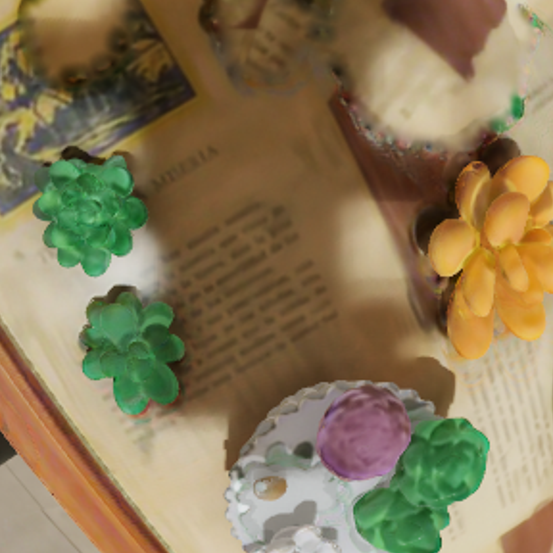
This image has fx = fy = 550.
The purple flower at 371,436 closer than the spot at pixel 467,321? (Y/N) Y.
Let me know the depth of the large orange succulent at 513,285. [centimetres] Approximately 13.5 cm.
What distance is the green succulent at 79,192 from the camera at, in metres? Approximately 0.118 m.
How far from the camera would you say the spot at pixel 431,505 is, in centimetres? Approximately 14.0 cm.
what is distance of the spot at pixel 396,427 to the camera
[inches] Approximately 5.1 in.
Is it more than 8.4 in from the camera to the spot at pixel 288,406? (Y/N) N.
